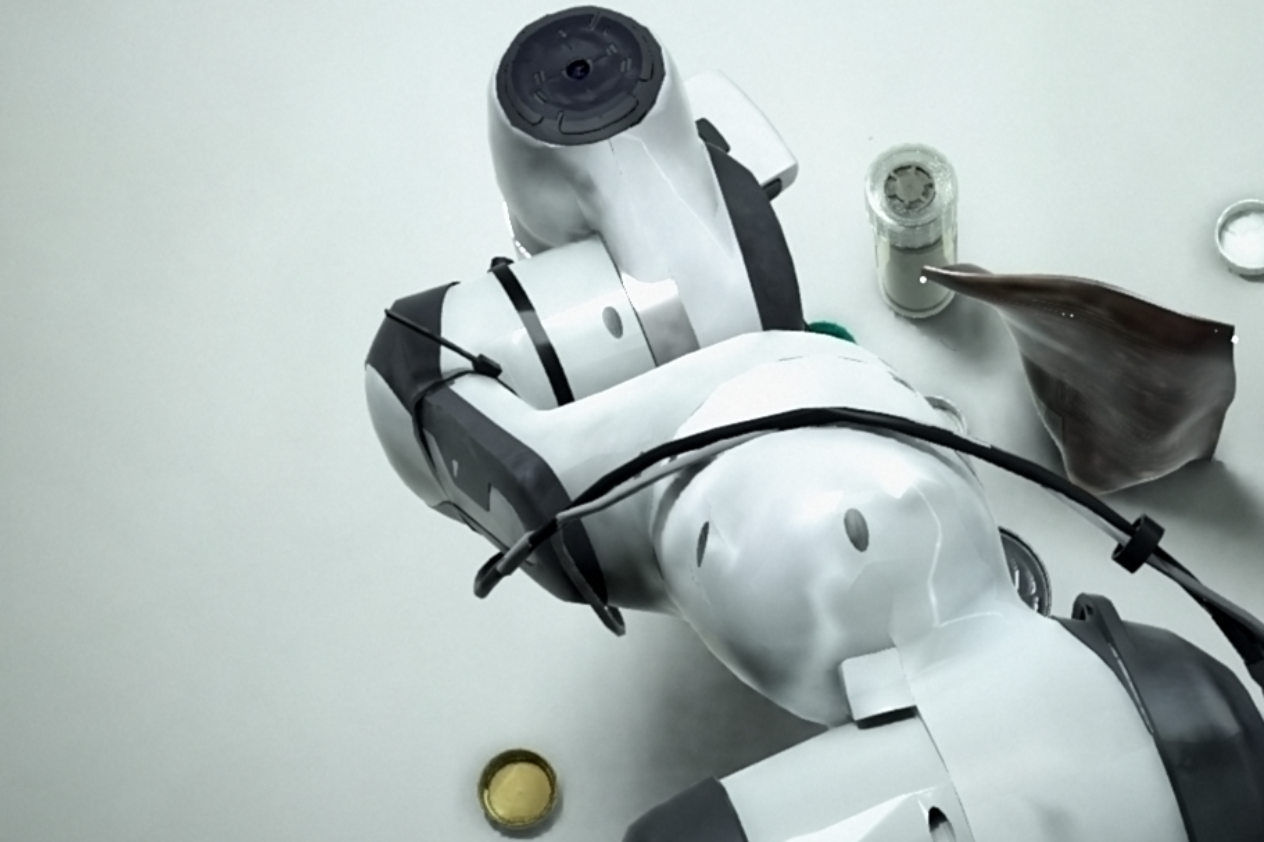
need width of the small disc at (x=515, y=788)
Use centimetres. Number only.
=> 4
